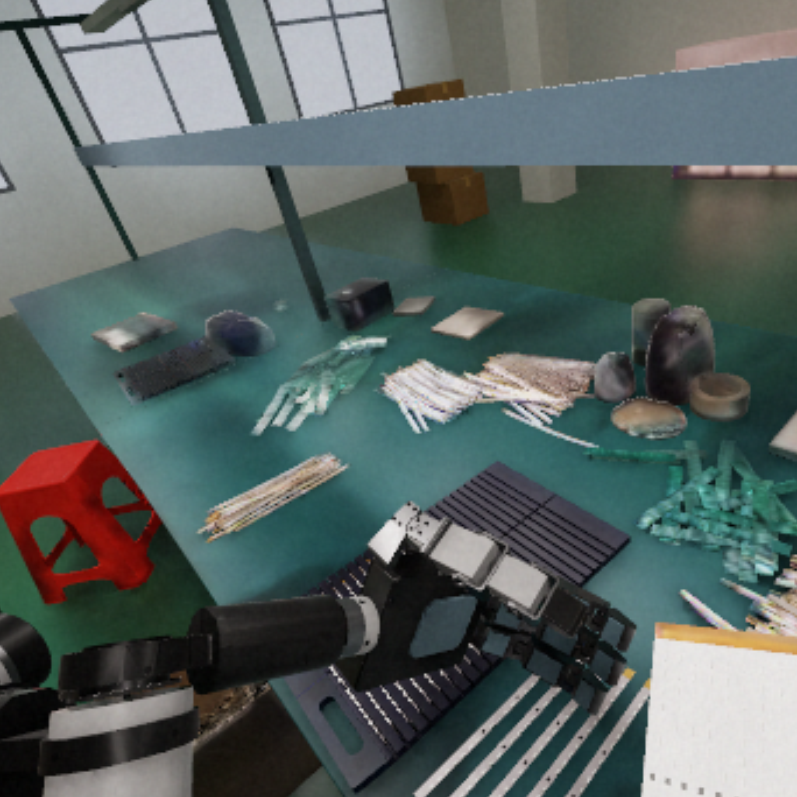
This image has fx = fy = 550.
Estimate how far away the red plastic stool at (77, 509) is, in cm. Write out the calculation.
Actual size ≈ 51.8 cm
Edge pixels: (49, 449), (112, 582)
Size in pixels = √((112 - 49)² + (582 - 449)²) = 147 px
Depth = focal length · actual size / size in pixels = 550 · 51.8 / 147 = 193.8 cm
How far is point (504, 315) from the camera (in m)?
1.530
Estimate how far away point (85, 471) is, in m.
1.842
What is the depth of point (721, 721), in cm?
32.9
